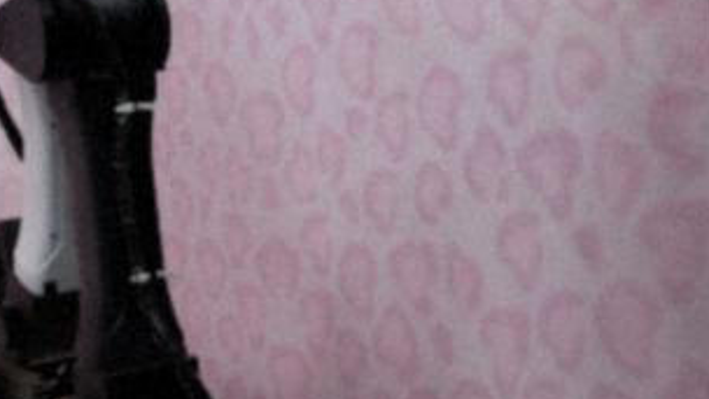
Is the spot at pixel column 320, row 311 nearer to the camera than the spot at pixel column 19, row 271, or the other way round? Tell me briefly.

It's the spot at pixel column 19, row 271.

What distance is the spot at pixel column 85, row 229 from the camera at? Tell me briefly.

It's about 36.9 in away.

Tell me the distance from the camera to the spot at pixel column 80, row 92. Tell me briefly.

35.7 in, roughly.

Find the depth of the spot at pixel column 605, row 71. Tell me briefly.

Looks like 39.3 in.

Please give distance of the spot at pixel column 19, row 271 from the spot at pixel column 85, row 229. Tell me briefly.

Best guess: 5.4 in.

